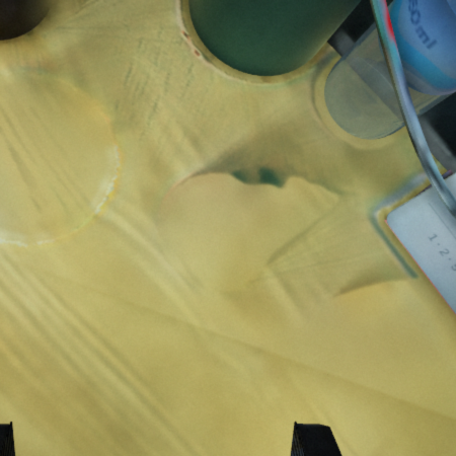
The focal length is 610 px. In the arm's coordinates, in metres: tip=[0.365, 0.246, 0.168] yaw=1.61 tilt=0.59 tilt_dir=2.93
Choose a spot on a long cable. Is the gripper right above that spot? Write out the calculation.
Long cable: pixel (454, 207)
Spot straight below the gripper: (103, 394)
Gap right in the image: about 0.197 m
Gap up in the image: about 0.107 m
Image right, in the arm's axes = (cos(yaw), sin(yaw)) = (cos(1.61), sin(1.61)) = (-0.039, 0.999)
Image up, in the arm's axes = (-sin(yaw), cos(yaw)) = (-0.999, -0.039)
Move = gap right * image right + gap up * image up = 0.197 * (-0.039, 0.999) + 0.107 * (-0.999, -0.039) = (-0.115, 0.193) m
Target = tip + move = (0.365, 0.246) + (-0.115, 0.193) = (0.250, 0.439) m
Distance to move = sqrt((-0.115)^2 + 0.193^2) = 0.225 m
Lined up (within 0.02 m)? 0.225 >= 0.02, so no
